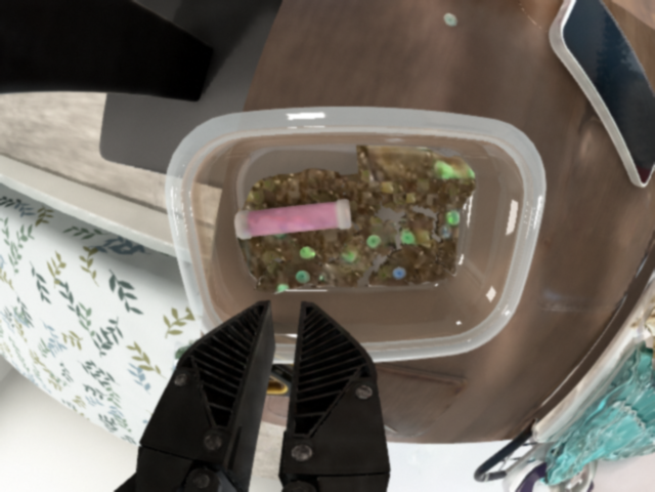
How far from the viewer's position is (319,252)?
15.2cm

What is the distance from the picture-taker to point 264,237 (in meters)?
0.15

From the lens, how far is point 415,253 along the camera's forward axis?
0.15 metres

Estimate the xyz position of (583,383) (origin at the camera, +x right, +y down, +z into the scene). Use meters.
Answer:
(0.268, 0.144, 0.187)

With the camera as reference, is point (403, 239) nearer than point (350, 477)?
No

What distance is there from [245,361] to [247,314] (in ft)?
0.08

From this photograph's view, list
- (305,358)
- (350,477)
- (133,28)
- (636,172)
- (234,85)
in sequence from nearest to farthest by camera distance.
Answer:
(350,477) < (305,358) < (636,172) < (133,28) < (234,85)

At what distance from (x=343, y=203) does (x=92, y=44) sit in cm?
39.0

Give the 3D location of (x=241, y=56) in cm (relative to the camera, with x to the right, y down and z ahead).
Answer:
(-20.5, -44.9, 55.4)

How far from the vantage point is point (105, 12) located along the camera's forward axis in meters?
0.20

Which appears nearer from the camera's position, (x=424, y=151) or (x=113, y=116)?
(x=424, y=151)

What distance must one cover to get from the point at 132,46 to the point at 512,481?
81.4 cm

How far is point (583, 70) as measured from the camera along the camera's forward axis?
10.2 centimetres

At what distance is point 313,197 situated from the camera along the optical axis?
141mm

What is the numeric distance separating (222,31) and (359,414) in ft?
2.54

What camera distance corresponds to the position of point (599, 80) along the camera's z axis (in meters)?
0.10

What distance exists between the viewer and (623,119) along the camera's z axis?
4.34 inches
